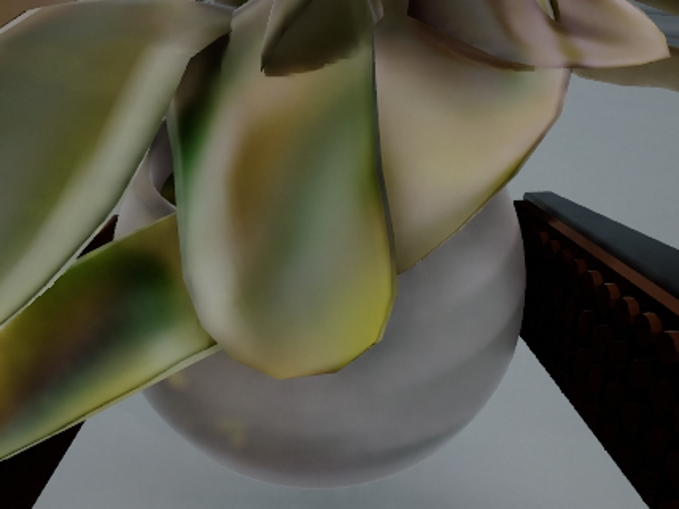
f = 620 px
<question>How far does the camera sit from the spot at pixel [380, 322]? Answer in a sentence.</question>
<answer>In camera coordinates, the spot at pixel [380, 322] has a depth of 3.5 centimetres.</answer>
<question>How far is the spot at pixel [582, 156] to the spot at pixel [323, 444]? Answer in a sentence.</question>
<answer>The spot at pixel [582, 156] and the spot at pixel [323, 444] sit about 48.2 centimetres from each other.</answer>
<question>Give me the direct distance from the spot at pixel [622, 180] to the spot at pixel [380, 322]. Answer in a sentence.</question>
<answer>Measured point to point, the spot at pixel [622, 180] and the spot at pixel [380, 322] are 48.5 centimetres apart.</answer>
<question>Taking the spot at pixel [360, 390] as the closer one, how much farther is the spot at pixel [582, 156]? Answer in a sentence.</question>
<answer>Subtracting the depth of the spot at pixel [360, 390] from that of the spot at pixel [582, 156] gives 43.2 centimetres.</answer>
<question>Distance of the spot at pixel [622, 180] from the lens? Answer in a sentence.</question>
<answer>The z-distance from the camera to the spot at pixel [622, 180] is 46.8 centimetres.</answer>
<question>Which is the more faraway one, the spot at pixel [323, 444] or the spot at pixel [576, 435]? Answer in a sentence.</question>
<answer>From the camera's viewpoint, the farther of the spot at pixel [323, 444] and the spot at pixel [576, 435] is the spot at pixel [576, 435].</answer>
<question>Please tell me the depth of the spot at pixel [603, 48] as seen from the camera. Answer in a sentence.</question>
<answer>The z-distance from the camera to the spot at pixel [603, 48] is 5.0 centimetres.</answer>
